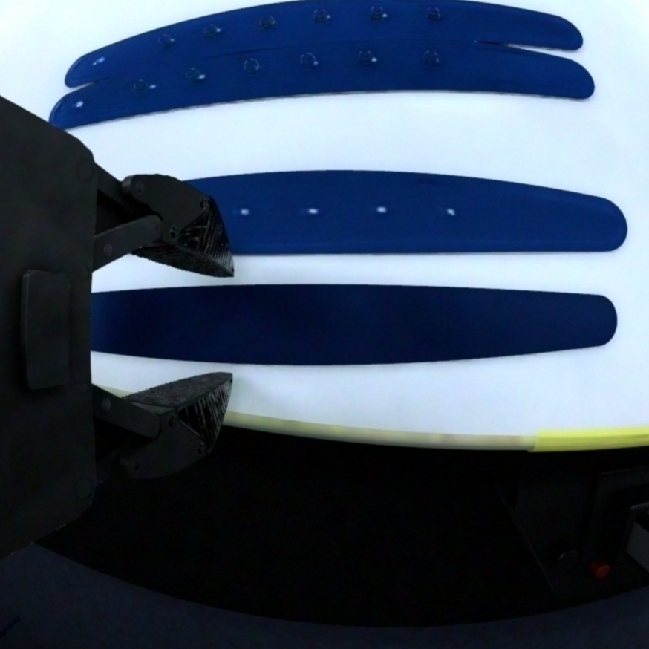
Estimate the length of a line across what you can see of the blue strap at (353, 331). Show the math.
Actual span ≈ 4.1 cm
Endpoints: (353, 284), (353, 364)
Span in pixels = 364 − 284 = 80 px
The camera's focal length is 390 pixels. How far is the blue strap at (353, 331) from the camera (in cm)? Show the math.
Depth = focal length × actual span / span in pixels = 390 × 4.1 / 80 = 20.0 cm
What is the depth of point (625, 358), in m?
0.194
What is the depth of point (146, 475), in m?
0.102
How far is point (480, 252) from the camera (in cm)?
19.7
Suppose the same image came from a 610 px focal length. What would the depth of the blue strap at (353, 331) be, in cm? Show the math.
Depth = focal length × actual span / span in pixels = 610 × 4.1 / 80 = 31.3 cm
